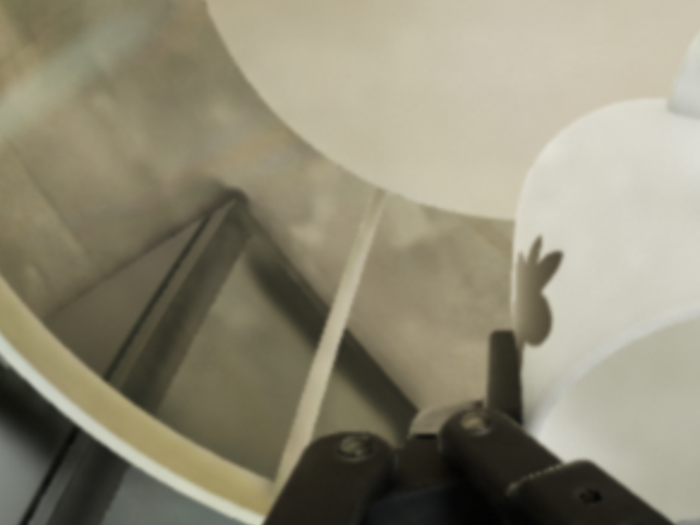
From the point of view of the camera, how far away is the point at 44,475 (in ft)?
1.788

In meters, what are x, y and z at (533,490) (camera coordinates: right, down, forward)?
(0.022, 0.028, 0.091)

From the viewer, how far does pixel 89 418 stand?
0.388 m

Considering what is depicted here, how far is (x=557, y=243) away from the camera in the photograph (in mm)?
144

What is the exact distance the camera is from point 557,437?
0.158m

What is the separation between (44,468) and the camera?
1.827 feet

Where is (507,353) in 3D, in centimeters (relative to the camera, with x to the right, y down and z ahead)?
(2.9, 1.7, 14.4)

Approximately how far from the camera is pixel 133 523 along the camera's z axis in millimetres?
528

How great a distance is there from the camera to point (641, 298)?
114 millimetres

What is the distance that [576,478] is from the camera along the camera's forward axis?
0.092 metres

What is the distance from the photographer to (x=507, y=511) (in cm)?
9.7

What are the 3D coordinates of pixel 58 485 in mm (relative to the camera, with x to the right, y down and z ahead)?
(-207, 152, 511)
